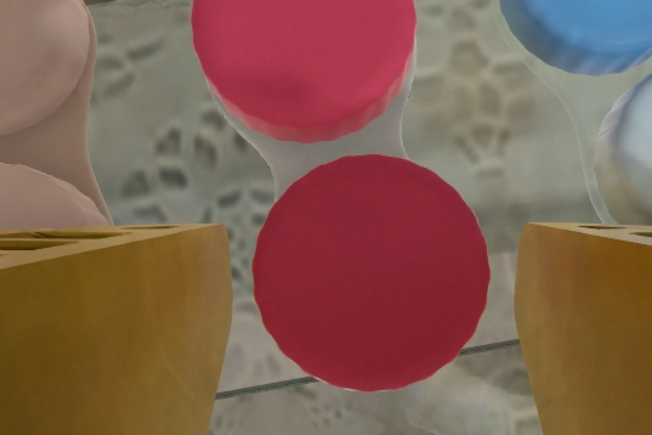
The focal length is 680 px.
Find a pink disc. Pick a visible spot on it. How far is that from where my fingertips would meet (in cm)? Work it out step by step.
Where the fingertips would meet: pixel (370, 264), depth ≈ 9.2 cm
Pink disc: pixel (401, 270), depth ≈ 7.8 cm
Forward = object depth - fingertip depth = 7.8 - 9.2 = -1.4 cm
Right of the fingertips ≈ 0.3 cm
Down from the fingertips ≈ 0.0 cm
Total distance = sqrt(forward^2 + right^2 + down^2) = sqrt((-1.4)^2 + 0.3^2 + 0.0^2) = 1.4 cm
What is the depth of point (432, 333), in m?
0.078
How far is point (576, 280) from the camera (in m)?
0.069
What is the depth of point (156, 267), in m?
0.062
